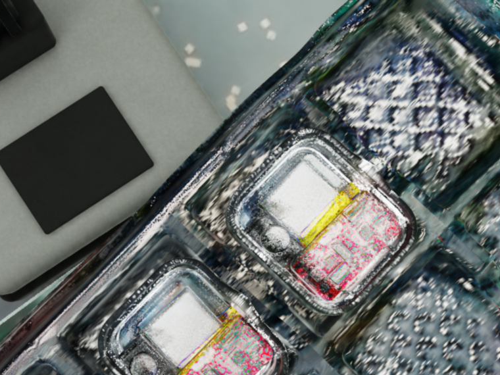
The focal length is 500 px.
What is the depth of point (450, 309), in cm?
14.0
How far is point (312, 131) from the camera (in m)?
0.13
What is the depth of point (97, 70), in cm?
77.7
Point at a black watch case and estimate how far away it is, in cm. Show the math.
Position in the image: (320, 241)
Opposite edges: (263, 162), (383, 277)
Span in the image = √((383 − 263)² + (277 − 162)²) = 166 px
Physical span ≈ 4.4 cm
Depth = focal length × physical span / span in the image = 500 × 4.4 / 166 = 13.3 cm
